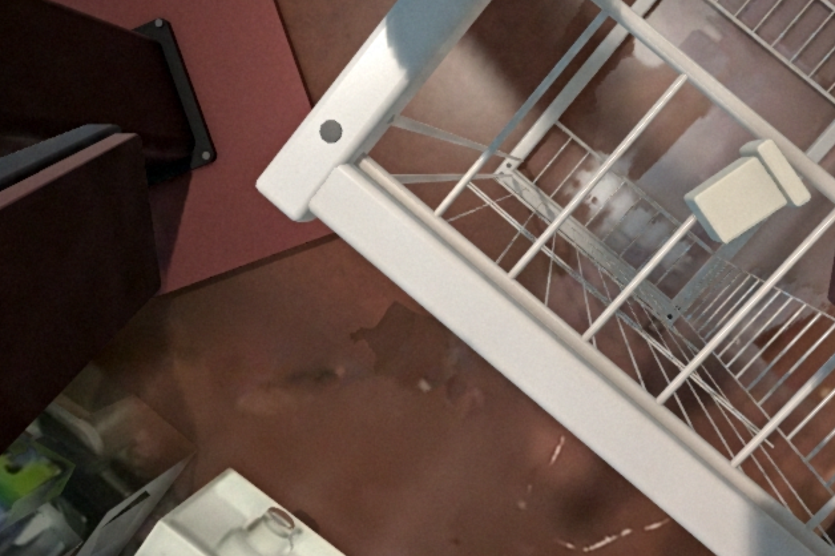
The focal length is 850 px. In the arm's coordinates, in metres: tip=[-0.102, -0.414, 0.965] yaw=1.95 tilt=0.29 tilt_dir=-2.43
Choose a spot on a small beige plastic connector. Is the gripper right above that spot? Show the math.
Small beige plastic connector: pixel (729, 210)
Where the gripper would land: (559, 192)
Error right in the image ≈ 0.052 m
Error up in the image ≈ -0.006 m
Image right, in the arm's axes = (cos(yaw), sin(yaw)) = (cos(1.95), sin(1.95)) = (-0.370, 0.929)
Image up, in the arm's axes = (-sin(yaw), cos(yaw)) = (-0.929, -0.370)
Move = error right × image right + error up × image up = 0.052 × (-0.370, 0.929) + (-0.006) × (-0.929, -0.370) = (-0.014, 0.051) m
Goal = tip + move = (-0.102, -0.414) + (-0.014, 0.051) = (-0.116, -0.363) m
Length of the move = √((-0.014)² + 0.051²) = 0.053 m
Lined up (within 0.02 m)? 0.053 ≥ 0.02, so no
